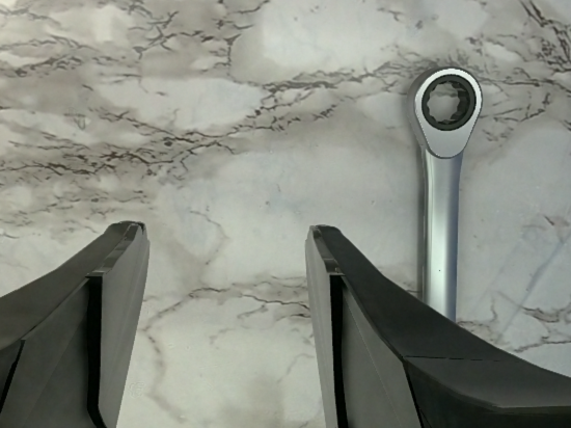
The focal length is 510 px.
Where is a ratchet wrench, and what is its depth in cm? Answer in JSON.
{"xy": [443, 167], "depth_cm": 24.4}
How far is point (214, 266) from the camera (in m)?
0.26
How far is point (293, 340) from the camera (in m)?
0.27
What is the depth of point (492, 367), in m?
0.07
